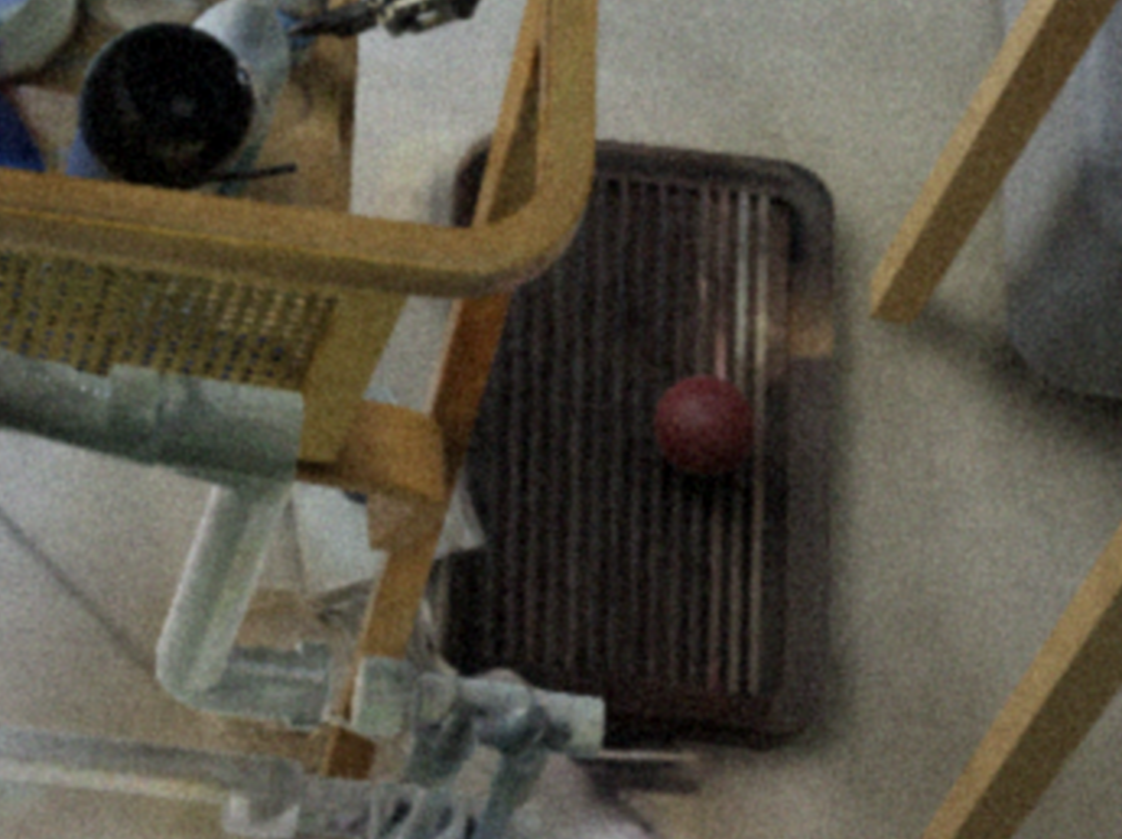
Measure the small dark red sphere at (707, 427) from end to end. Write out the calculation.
Actual span ≈ 7.0 cm
Edge pixels: (669, 390), (741, 461)
Span in pixels = √((741 - 669)² + (461 - 390)²) = 101 px
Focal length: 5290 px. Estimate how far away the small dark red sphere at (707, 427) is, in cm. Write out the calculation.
Distance from the camera = focal length × actual span / span in pixels = 5290 × 7.0 / 101 = 366.6 cm
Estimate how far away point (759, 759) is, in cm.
361.3
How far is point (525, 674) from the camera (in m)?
3.576
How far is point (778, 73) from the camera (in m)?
3.943
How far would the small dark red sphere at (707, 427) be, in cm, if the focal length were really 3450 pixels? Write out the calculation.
Distance from the camera = focal length × actual span / span in pixels = 3450 × 7.0 / 101 = 239.1 cm
